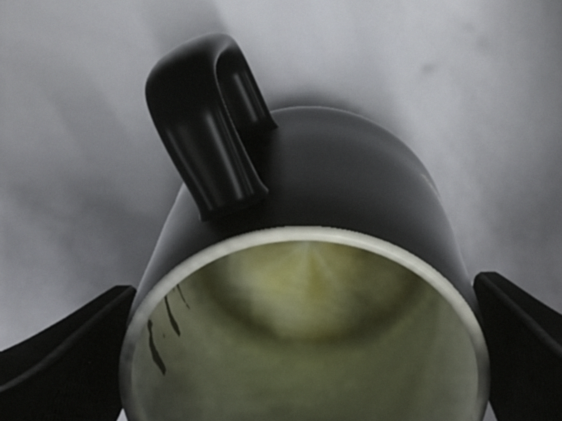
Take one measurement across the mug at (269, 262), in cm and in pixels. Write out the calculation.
Real span ~ 6.9 cm
Opposite edges: (150, 261), (465, 266)
Apparent span = sqrt((465 - 150)**2 + (266 - 261)**2) = 315 px
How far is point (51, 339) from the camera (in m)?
0.12
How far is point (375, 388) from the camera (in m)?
0.18
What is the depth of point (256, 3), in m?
0.19
